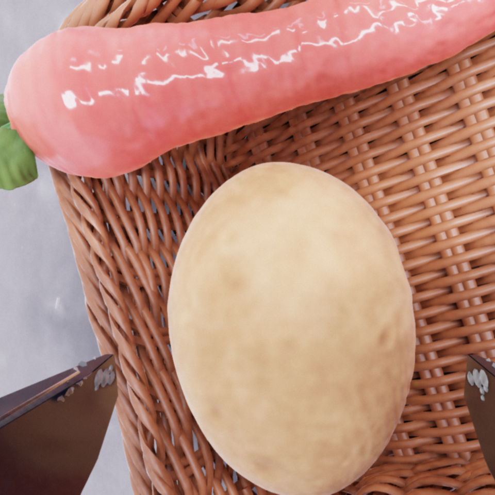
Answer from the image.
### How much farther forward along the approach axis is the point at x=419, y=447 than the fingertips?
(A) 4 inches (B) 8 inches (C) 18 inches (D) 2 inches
D

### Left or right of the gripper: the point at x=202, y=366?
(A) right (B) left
B

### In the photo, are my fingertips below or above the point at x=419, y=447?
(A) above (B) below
A

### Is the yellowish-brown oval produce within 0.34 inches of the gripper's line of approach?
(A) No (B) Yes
A

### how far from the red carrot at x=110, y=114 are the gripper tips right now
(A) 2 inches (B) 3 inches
B

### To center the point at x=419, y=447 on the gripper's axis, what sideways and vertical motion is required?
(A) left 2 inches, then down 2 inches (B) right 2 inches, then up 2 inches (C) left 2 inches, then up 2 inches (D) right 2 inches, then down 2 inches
D

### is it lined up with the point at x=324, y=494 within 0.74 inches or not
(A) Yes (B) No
B

